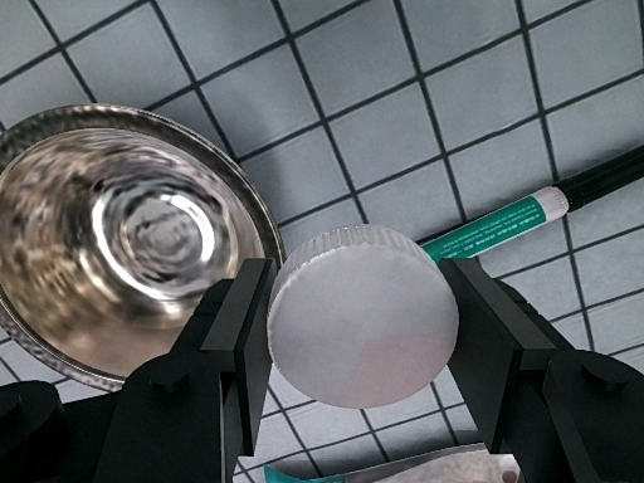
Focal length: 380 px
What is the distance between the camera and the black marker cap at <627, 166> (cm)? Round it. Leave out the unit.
17

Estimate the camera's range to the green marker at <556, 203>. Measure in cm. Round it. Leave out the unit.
18

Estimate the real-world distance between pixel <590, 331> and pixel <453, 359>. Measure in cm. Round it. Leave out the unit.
19

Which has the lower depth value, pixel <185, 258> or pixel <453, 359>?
pixel <453, 359>

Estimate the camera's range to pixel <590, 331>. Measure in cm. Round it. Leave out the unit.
22

